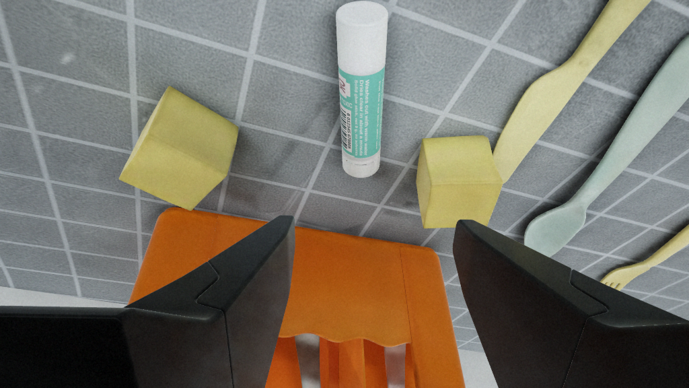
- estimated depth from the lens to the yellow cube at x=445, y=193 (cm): 19.2
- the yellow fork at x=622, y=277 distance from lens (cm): 32.5
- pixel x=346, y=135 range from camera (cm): 18.5
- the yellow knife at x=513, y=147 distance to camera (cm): 21.0
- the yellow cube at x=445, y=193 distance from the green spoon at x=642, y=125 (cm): 10.2
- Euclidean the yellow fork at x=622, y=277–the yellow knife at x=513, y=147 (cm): 20.3
